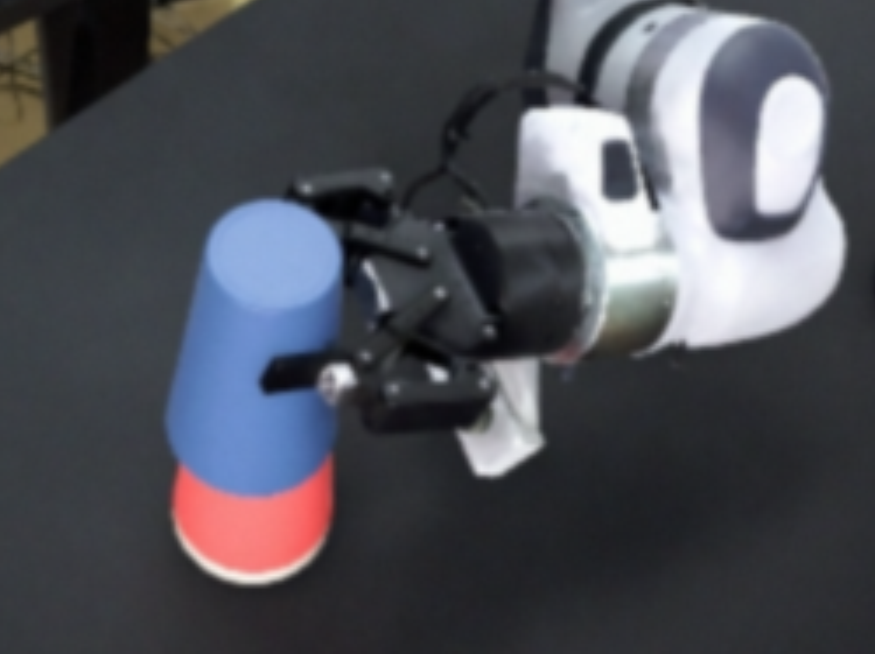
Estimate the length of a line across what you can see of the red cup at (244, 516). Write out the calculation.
Physical span ≈ 8.5 cm
Edge pixels: (175, 521), (332, 510)
Span in the image = sqrt((332 - 175)^2 + (521 - 510)^2) = 157 px
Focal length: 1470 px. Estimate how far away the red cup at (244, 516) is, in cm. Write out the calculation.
Distance from the camera = focal length * physical span / span in the image = 1470 * 8.5 / 157 = 79.6 cm
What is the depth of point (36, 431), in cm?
84.5
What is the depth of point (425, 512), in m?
0.833
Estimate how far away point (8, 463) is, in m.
0.832
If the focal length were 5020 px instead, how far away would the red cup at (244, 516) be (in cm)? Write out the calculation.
Distance from the camera = focal length * physical span / span in the image = 5020 * 8.5 / 157 = 271.8 cm
